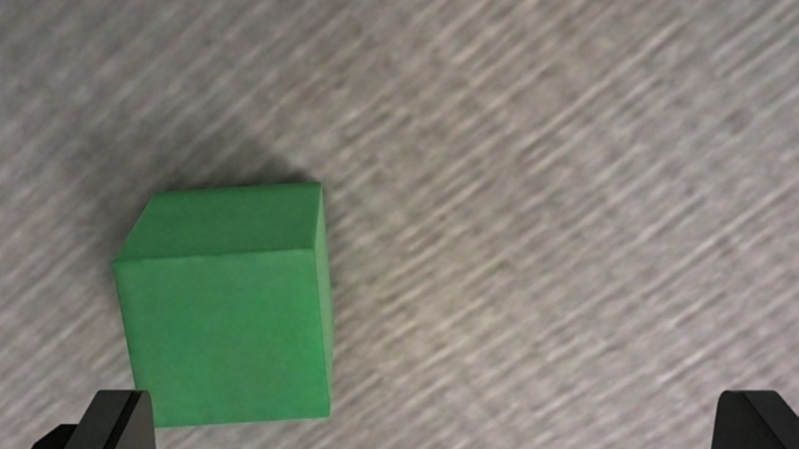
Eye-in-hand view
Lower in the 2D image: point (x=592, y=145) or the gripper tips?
the gripper tips
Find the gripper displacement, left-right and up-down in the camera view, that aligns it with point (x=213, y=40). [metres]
0.055 m to the left / 0.043 m up
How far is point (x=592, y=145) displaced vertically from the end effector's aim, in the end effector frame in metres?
0.012 m up
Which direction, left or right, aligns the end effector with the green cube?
left
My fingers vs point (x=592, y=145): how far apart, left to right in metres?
0.056 m to the right
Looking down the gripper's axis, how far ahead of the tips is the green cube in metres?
0.084 m
